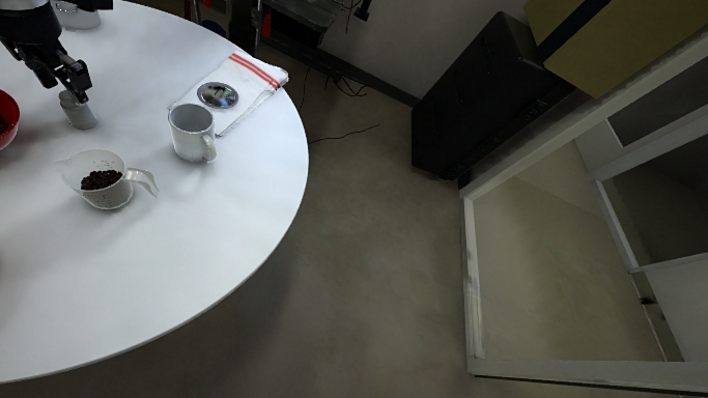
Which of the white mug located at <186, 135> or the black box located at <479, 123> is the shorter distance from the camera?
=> white mug
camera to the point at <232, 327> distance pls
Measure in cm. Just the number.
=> 107.3
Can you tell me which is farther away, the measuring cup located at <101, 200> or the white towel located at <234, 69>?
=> white towel
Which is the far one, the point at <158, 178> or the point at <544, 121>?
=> point at <544, 121>
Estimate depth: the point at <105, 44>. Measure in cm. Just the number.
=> 62.1
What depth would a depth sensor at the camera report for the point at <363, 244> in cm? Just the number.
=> 150.6
